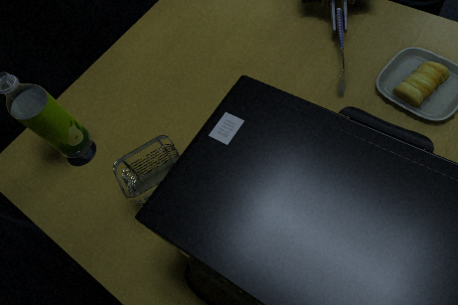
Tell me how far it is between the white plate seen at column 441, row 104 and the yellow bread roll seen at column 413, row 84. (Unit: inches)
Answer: ~2.6 in
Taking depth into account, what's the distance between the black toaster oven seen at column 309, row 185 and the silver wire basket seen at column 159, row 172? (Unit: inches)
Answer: ~13.2 in
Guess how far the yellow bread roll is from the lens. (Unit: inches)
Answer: ~24.9 in
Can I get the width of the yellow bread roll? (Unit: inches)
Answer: ~2.1 in
